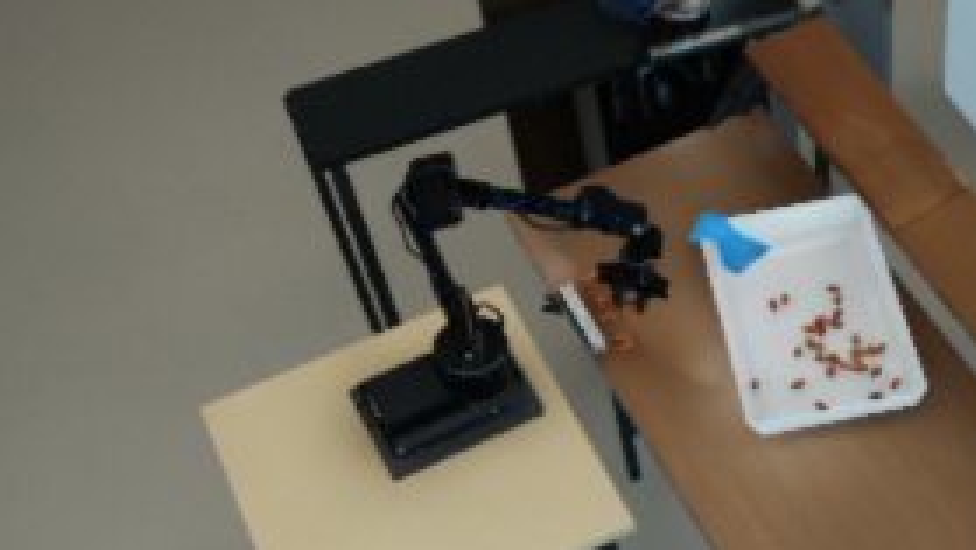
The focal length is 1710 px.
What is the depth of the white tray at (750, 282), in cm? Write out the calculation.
Actual span: about 24.4 cm
Opposite edges: (724, 335), (891, 283)
Span in pixels = sqrt((891 - 724)^2 + (335 - 283)^2) = 175 px
Distance = focal length * actual span / span in pixels = 1710 * 24.4 / 175 = 238.4 cm
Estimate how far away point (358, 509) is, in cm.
231.3
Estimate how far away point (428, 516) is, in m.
2.298
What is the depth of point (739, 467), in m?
2.262
